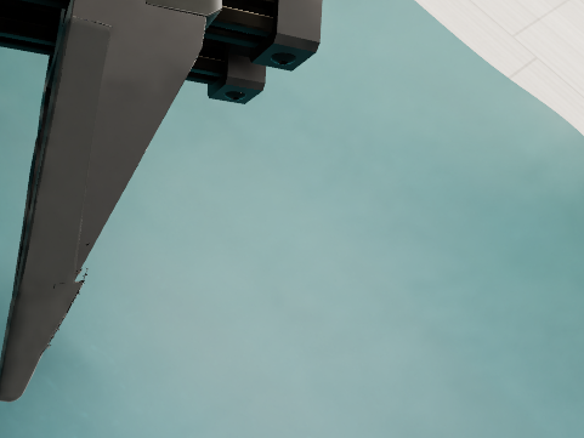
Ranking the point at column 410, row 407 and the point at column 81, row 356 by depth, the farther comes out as the point at column 410, row 407.
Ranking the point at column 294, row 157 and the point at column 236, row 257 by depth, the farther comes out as the point at column 294, row 157.
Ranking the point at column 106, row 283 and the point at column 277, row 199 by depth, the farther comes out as the point at column 277, row 199.
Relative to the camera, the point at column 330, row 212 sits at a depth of eleven inches.
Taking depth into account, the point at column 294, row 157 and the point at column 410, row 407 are four inches apart.
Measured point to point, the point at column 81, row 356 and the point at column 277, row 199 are four inches apart.
